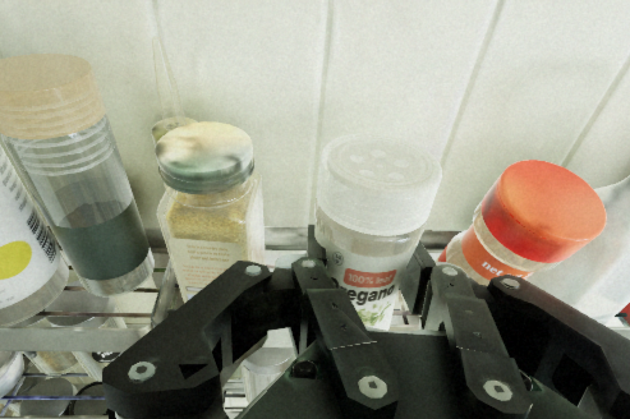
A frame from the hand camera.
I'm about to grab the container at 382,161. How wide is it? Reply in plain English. The container at 382,161 has a width of 4.1cm.
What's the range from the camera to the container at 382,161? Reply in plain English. The z-distance from the camera to the container at 382,161 is 13.1cm.
